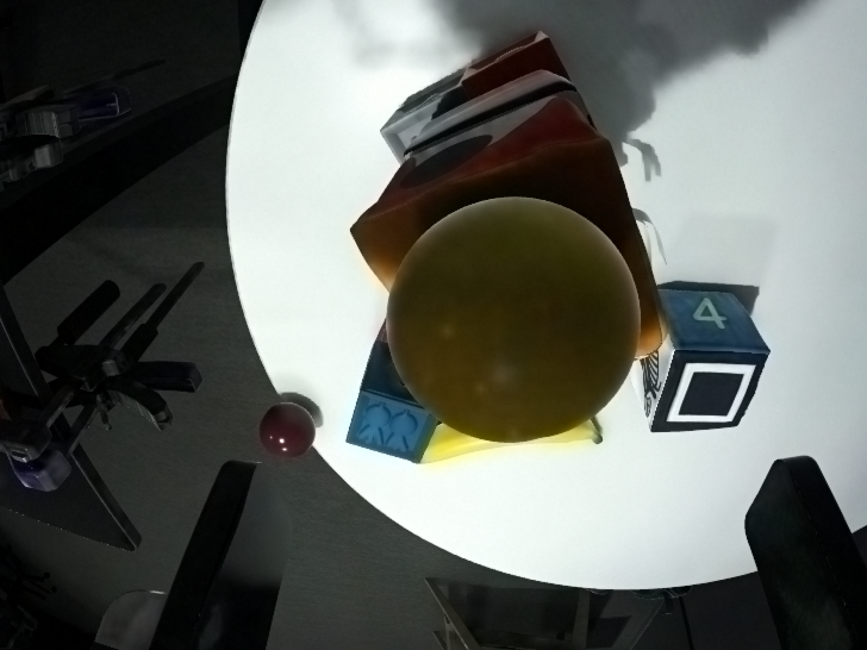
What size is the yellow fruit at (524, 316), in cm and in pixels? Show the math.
Actual size: about 5.6 cm
Endpoints: (388, 345), (637, 293)
Size in the image = sqrt((637 - 388)^2 + (345 - 293)^2) = 254 px
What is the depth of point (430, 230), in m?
0.122
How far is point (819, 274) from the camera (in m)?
0.396
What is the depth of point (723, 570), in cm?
65.9
